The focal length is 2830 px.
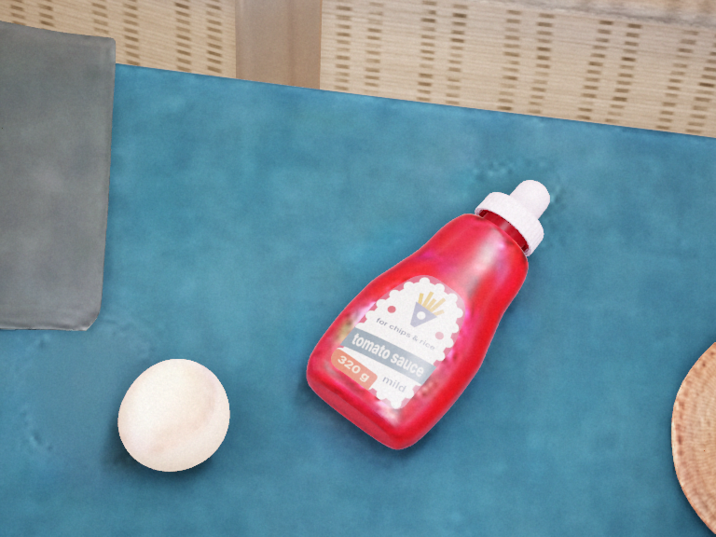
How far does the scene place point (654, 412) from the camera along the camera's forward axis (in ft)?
5.20

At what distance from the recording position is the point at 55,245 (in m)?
1.62

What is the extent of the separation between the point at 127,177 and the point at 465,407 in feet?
0.79

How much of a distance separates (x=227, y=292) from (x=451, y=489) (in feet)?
0.57

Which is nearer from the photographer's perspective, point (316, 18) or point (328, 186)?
point (328, 186)

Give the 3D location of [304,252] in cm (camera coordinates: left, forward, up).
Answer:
(3.1, 162.1, 0.9)

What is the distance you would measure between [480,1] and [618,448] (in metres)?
0.61

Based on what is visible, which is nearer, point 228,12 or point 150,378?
point 150,378

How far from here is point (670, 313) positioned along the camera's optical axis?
5.278ft

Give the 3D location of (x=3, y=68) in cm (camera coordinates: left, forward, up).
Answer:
(20.8, 166.3, 11.7)

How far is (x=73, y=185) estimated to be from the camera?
5.359 ft

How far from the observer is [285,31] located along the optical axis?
7.091 ft

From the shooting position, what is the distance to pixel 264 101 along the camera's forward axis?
1.66 meters

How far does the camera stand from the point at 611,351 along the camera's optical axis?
5.246 ft

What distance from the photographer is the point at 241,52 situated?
2184 millimetres

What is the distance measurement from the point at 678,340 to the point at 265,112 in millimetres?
275

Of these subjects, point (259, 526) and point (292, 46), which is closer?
point (259, 526)
